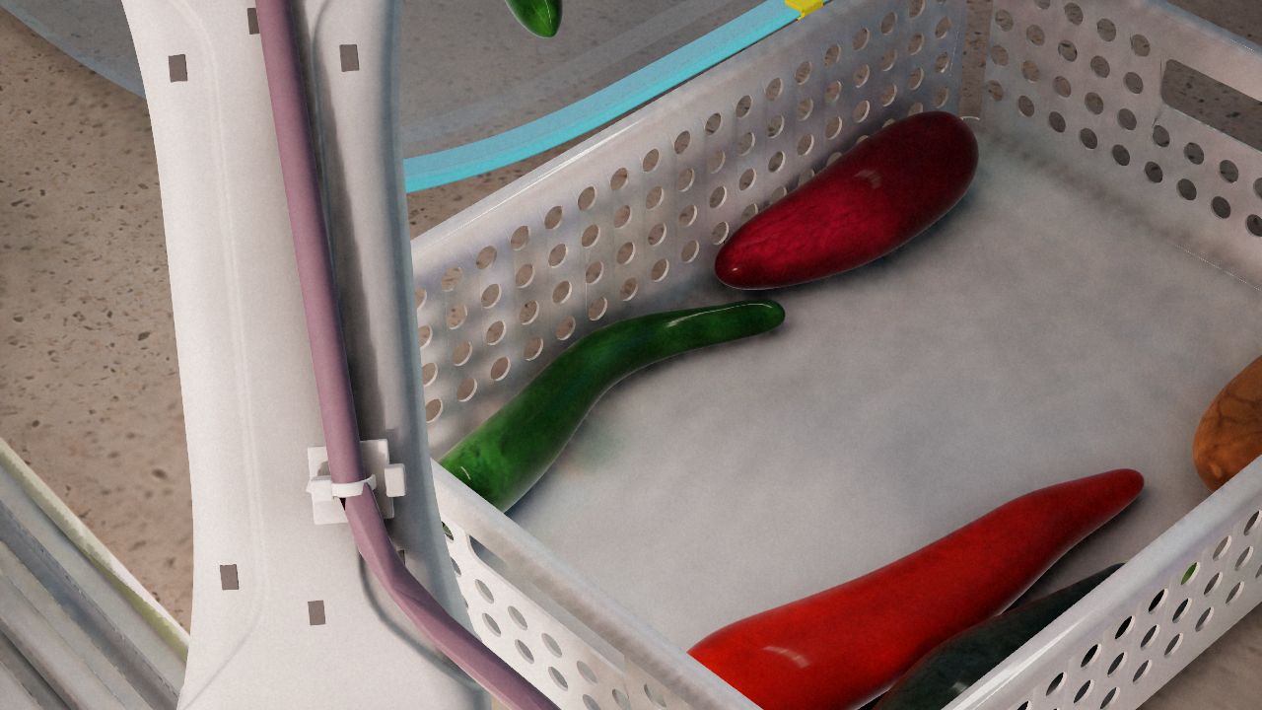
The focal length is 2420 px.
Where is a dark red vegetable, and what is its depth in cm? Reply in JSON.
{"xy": [898, 199], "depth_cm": 85.0}
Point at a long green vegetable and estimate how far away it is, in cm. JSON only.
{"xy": [633, 343], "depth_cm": 81.6}
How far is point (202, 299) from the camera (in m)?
0.475
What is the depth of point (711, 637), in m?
0.693
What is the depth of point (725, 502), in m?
0.778
